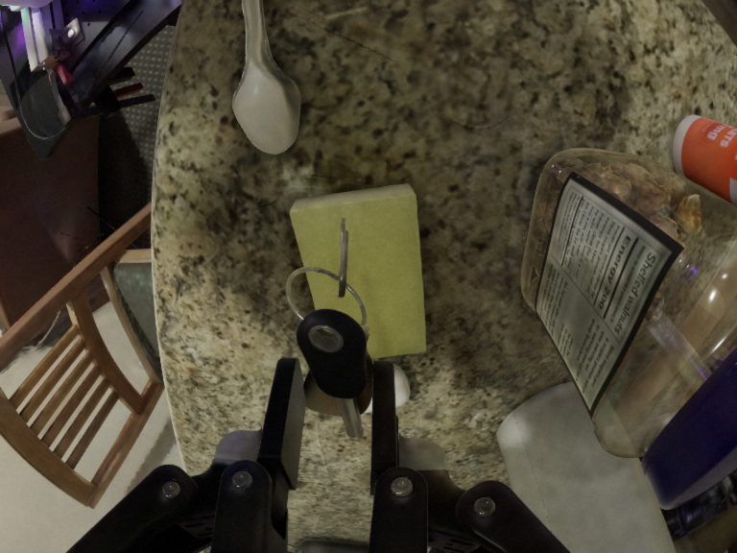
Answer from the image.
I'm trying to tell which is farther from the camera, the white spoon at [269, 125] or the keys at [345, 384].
the white spoon
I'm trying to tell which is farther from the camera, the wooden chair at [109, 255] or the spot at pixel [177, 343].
the wooden chair at [109, 255]
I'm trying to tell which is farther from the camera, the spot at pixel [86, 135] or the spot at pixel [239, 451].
the spot at pixel [86, 135]
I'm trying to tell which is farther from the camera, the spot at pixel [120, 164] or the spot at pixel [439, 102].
the spot at pixel [120, 164]
